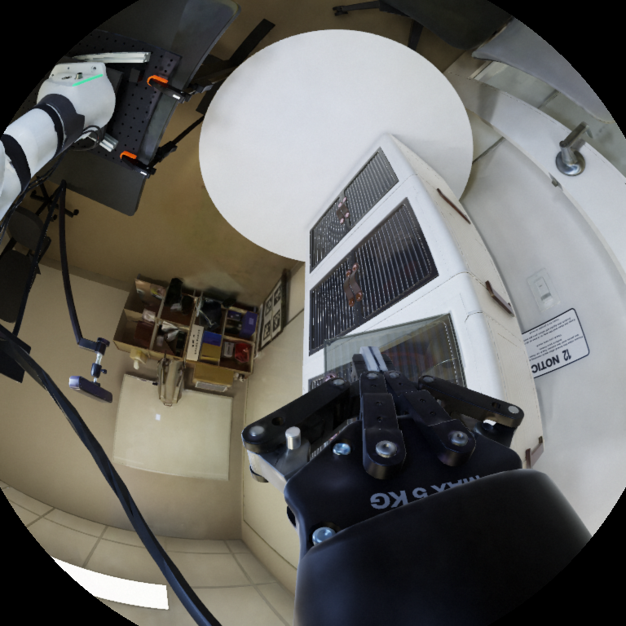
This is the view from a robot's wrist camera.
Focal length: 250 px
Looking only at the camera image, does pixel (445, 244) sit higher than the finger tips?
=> Yes.
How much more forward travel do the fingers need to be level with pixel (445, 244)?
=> Around 19.5cm.
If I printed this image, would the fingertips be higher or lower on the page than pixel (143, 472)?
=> Higher.
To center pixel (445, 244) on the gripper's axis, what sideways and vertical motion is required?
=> 16.3cm right and 8.9cm up.
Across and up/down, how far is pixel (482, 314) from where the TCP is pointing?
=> 17.7cm right and 0.5cm up.
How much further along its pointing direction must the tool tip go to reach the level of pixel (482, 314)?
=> Around 10.4cm.
